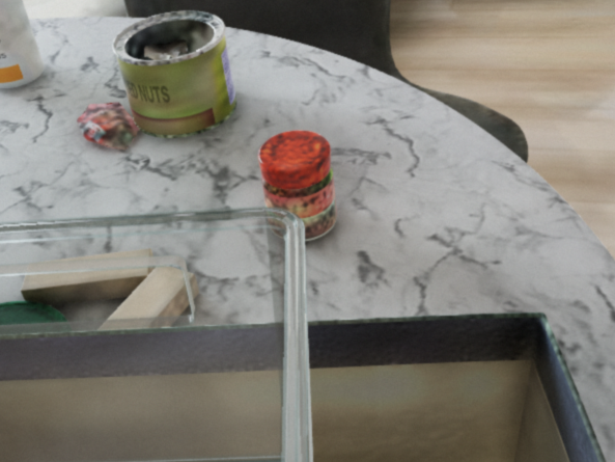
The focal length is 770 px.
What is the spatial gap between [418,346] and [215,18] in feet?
1.332

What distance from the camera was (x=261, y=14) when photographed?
121.9cm

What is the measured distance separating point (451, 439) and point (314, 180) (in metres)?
0.197

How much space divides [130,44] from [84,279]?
0.238 m

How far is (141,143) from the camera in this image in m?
0.586

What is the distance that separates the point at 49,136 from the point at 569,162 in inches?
55.79

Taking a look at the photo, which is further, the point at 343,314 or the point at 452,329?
the point at 343,314

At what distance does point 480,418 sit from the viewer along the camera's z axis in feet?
0.946

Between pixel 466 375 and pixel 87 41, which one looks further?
pixel 87 41

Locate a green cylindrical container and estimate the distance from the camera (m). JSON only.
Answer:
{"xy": [157, 77], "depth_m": 0.556}

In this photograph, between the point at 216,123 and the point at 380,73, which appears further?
the point at 380,73

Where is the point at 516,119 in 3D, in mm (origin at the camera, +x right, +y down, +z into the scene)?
(512, -270, 1937)

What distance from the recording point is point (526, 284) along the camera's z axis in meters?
0.430

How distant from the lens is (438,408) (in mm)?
285

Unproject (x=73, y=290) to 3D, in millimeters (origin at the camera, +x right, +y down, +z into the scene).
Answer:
(-138, 35, 444)

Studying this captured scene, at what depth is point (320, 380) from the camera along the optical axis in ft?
0.906

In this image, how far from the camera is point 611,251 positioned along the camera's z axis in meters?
1.538

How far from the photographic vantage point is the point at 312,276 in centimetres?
45.1
